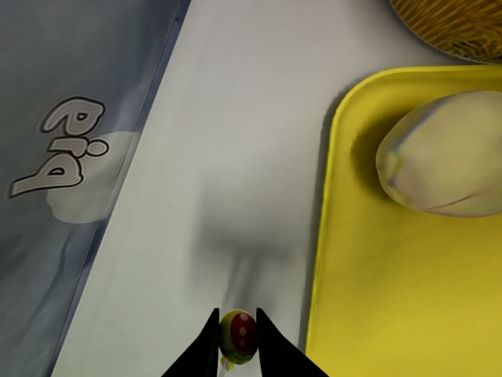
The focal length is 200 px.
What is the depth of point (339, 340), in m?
0.183
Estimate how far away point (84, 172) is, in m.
0.209
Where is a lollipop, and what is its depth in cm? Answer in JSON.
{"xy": [237, 331], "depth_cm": 11.3}
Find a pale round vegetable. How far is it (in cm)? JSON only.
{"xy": [447, 148], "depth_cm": 9.9}
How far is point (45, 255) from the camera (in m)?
0.223
